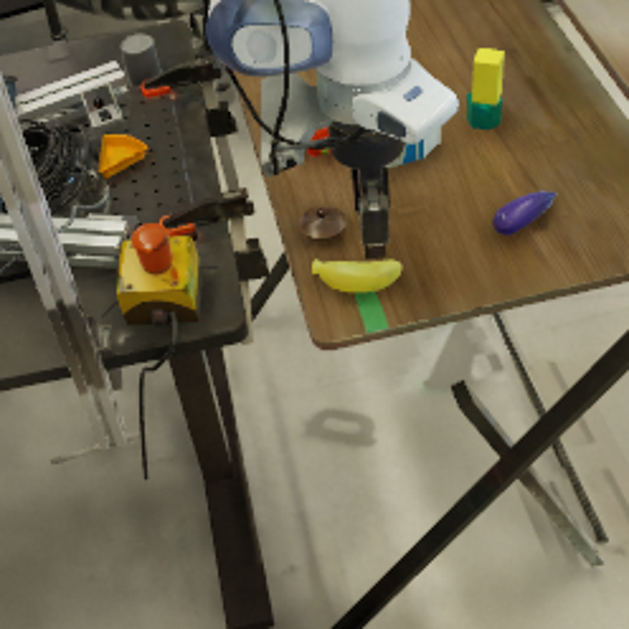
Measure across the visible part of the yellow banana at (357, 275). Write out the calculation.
Actual span ≈ 8.4 cm
Edge pixels: (319, 274), (397, 277)
Apparent span = √((397 − 319)² + (277 − 274)²) = 78 px
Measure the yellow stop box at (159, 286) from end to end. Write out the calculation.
Actual span ≈ 11.0 cm
Edge pixels: (159, 223), (159, 327)
Apparent span = 327 − 223 = 104 px
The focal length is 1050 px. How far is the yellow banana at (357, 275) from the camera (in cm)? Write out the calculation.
Distance from the camera = focal length × actual span ÷ apparent span = 1050 × 8.4 ÷ 78 = 113.1 cm
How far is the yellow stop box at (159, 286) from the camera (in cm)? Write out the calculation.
Distance from the camera = focal length × actual span ÷ apparent span = 1050 × 11.0 ÷ 104 = 111.1 cm
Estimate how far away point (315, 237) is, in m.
1.189
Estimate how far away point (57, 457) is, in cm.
184.9
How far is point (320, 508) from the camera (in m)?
1.728
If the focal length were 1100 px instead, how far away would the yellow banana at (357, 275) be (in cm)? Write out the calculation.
Distance from the camera = focal length × actual span ÷ apparent span = 1100 × 8.4 ÷ 78 = 118.5 cm
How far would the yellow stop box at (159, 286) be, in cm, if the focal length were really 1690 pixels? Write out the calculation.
Distance from the camera = focal length × actual span ÷ apparent span = 1690 × 11.0 ÷ 104 = 178.8 cm
